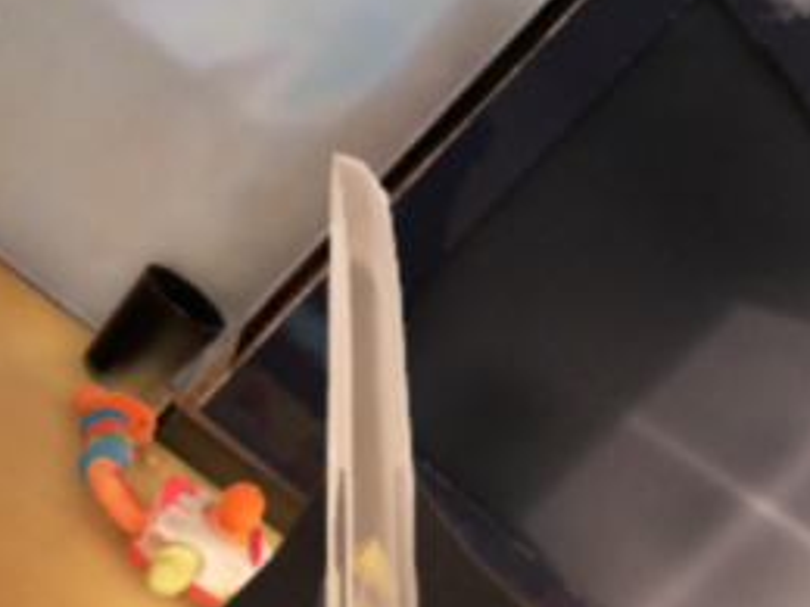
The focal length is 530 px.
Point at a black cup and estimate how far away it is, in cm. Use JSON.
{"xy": [135, 337], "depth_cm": 39.0}
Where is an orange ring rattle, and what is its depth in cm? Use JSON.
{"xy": [119, 428], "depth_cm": 33.1}
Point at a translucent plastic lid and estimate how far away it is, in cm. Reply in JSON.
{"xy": [366, 552], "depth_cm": 6.4}
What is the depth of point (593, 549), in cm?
45.0
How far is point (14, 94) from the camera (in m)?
0.414
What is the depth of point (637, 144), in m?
0.390
